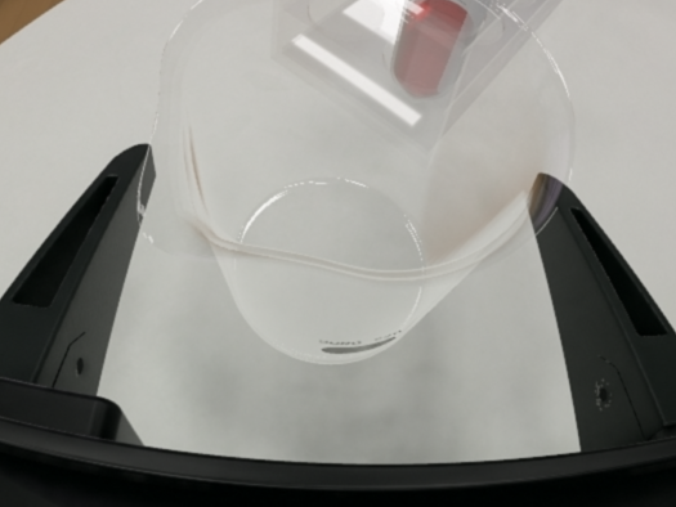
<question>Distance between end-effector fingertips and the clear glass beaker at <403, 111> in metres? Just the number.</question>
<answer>0.034</answer>
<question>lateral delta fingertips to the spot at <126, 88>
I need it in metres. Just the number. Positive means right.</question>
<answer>-0.093</answer>
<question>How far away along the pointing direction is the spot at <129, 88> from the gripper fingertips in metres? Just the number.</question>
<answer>0.090</answer>
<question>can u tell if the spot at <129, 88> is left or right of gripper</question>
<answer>left</answer>
